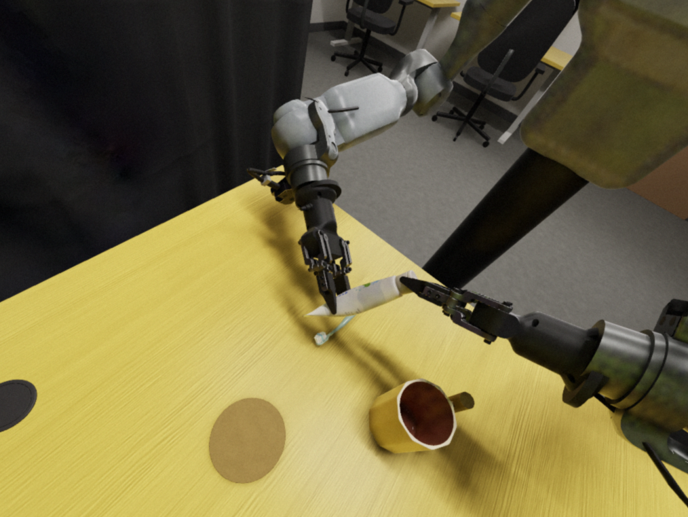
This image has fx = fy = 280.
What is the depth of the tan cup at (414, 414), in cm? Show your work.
Physical span ≈ 13.3 cm
Opposite edges: (369, 419), (463, 410)
Span in the image = √((463 - 369)² + (419 - 410)²) = 94 px
Depth = focal length · physical span / span in the image = 280 · 13.3 / 94 = 39.6 cm
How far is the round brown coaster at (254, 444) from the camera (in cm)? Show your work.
Physical span ≈ 10.0 cm
Opposite edges: (214, 424), (280, 457)
Span in the image = √((280 - 214)² + (457 - 424)²) = 74 px
Depth = focal length · physical span / span in the image = 280 · 10.0 / 74 = 37.8 cm
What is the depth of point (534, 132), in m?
0.491
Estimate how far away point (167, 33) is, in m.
0.796
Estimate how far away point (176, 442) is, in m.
0.361
